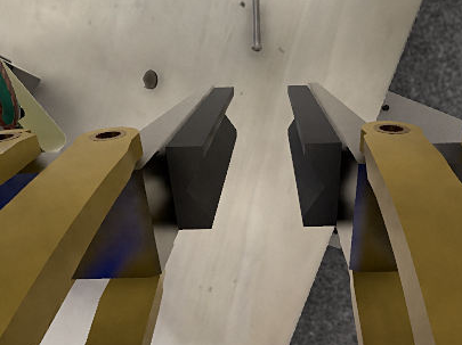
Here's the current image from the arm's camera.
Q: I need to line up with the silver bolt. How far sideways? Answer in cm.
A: Left: 0.4 cm
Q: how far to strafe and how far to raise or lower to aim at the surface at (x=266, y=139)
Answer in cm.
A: Right: 0.1 cm / down: 2.6 cm
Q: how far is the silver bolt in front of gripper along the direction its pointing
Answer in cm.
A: 6.1 cm
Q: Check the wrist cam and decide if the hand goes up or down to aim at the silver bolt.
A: Up
